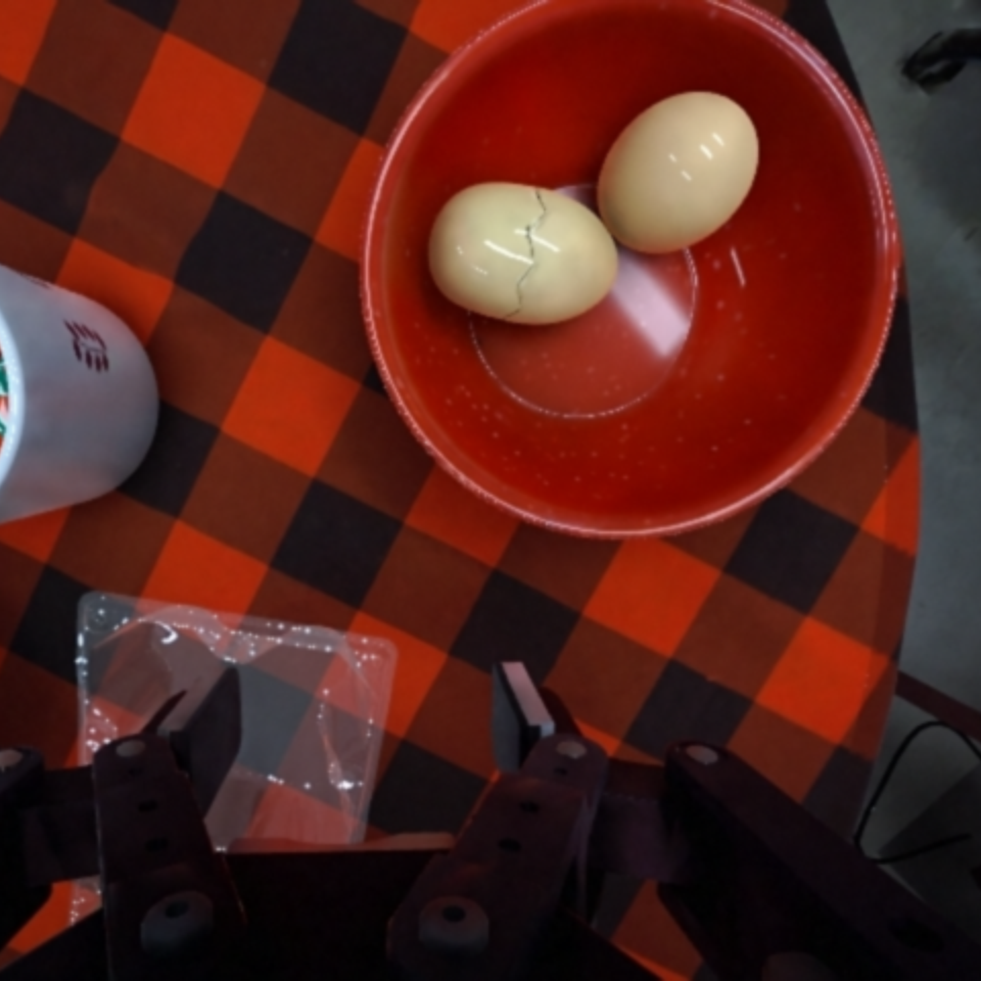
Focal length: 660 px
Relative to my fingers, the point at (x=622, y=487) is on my right.
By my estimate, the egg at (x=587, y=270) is 21.3cm from the camera.
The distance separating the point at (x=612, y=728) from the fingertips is 15.4cm.
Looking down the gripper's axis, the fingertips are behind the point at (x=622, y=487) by 7.3cm.
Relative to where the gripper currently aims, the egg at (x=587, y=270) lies 6.8cm right and 11.4cm up.
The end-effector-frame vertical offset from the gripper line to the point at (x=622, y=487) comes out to 4.3cm up.
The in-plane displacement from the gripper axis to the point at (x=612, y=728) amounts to 9.6cm right and 6.0cm down.
